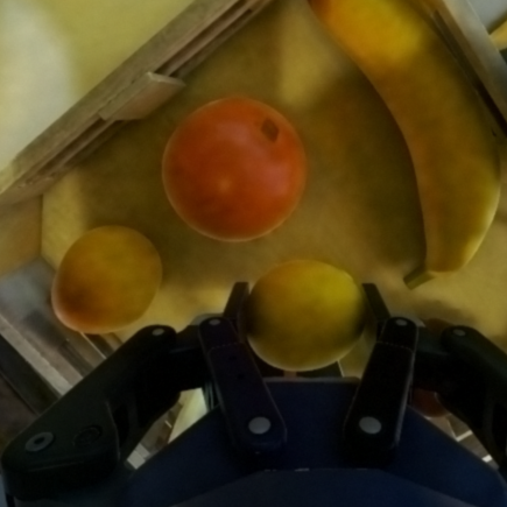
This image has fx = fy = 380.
how wide would u say the round orange-red fruit at (219, 174) is
[A] 2.6 inches [B] 4.7 inches
Answer: A
The yellow lemon — how wide is it in reality?
[A] 8.8 inches [B] 2.0 inches [C] 4.2 inches
Answer: B
Looking at the yellow orange peach, how wide is it?
[A] 4.2 inches [B] 2.0 inches [C] 9.1 inches
Answer: B
distance camera the yellow orange peach
[A] 7.4 inches [B] 3.3 inches [C] 4.9 inches
Answer: A
